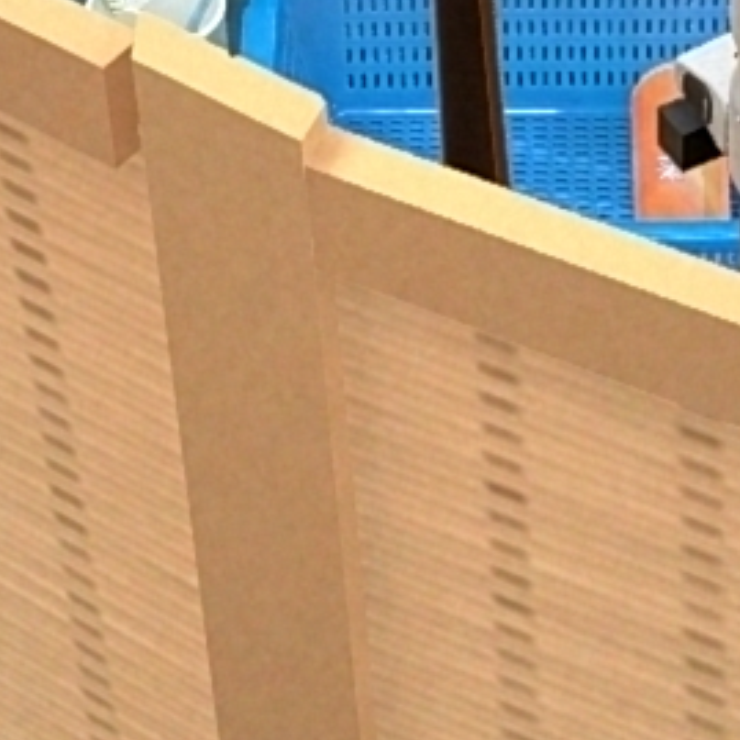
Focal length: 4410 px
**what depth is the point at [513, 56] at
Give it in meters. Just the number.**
2.60

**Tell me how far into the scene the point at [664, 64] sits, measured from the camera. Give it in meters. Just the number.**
2.56

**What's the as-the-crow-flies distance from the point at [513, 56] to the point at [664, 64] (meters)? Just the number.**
0.10

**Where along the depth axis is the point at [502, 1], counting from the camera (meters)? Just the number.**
2.58

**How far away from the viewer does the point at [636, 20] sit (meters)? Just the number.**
2.67

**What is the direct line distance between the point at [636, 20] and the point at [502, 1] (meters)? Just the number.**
0.13

